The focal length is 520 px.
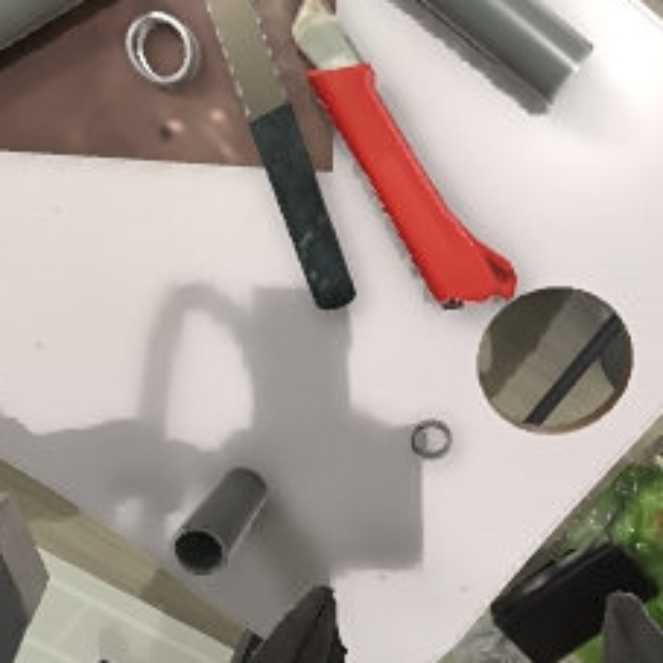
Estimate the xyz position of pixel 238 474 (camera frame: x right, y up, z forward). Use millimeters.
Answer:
(-39, -74, 286)

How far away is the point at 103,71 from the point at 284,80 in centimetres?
7.7

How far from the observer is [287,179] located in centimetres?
24.2

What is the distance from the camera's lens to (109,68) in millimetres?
254

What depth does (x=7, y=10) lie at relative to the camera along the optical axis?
23.7 centimetres

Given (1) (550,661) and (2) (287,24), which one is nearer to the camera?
(2) (287,24)

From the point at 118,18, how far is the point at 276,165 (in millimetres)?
85

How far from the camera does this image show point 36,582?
157 mm

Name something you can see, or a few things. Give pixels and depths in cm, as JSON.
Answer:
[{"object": "red utility knife", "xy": [416, 194], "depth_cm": 21.9}, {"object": "saw", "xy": [281, 132], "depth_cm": 23.8}]

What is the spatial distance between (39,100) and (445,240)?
0.186 m

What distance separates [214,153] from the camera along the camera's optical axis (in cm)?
25.2

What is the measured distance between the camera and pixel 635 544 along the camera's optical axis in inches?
17.96

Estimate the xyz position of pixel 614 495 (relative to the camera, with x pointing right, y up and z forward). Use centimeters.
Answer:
(29.0, -16.4, 46.5)

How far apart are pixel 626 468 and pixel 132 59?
498mm

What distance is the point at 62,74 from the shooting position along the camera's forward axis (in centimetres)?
26.0

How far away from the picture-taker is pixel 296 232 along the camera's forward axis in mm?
247
